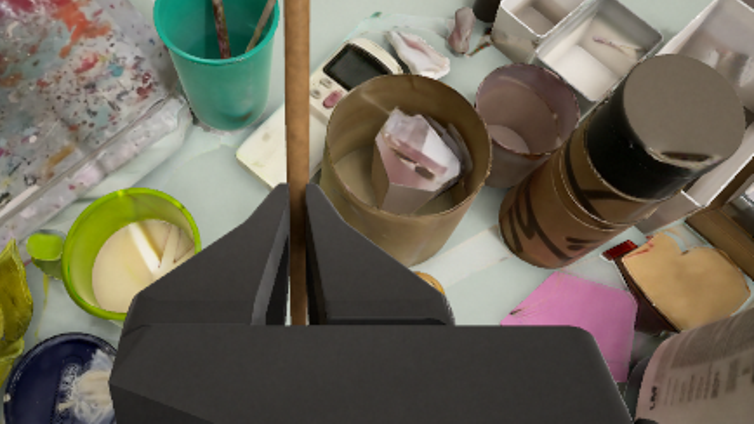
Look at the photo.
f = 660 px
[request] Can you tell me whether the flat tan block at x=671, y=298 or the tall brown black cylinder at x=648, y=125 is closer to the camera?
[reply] tall brown black cylinder
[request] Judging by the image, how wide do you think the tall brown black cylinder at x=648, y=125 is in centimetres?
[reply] 6.6
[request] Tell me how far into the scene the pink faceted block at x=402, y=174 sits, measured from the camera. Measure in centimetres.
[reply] 48.7
